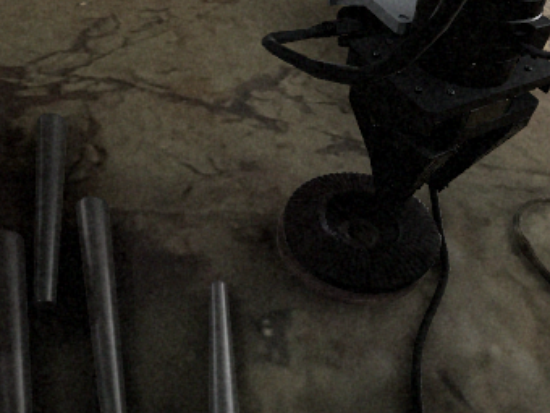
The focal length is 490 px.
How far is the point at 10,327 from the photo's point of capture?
0.260 m

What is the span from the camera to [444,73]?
23.4cm

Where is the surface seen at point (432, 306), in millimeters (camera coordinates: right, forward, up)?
(102, 290, -64)

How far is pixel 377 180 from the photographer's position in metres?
0.306

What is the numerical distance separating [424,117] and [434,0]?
5.1cm

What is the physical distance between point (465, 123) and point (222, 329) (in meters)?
0.165

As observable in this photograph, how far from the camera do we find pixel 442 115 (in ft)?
0.723

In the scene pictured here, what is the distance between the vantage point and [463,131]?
0.781 ft

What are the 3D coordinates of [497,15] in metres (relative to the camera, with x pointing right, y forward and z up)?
(0.098, 0.208, 0.081)

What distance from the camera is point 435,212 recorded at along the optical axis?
13.30 inches

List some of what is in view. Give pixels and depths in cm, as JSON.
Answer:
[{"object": "dark flap disc", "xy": [311, 222], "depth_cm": 31.3}, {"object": "grinding disc", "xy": [351, 297], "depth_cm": 29.2}]

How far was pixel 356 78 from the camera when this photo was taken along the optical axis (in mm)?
166

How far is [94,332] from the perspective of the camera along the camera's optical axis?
0.863 feet

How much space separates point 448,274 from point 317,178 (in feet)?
0.367
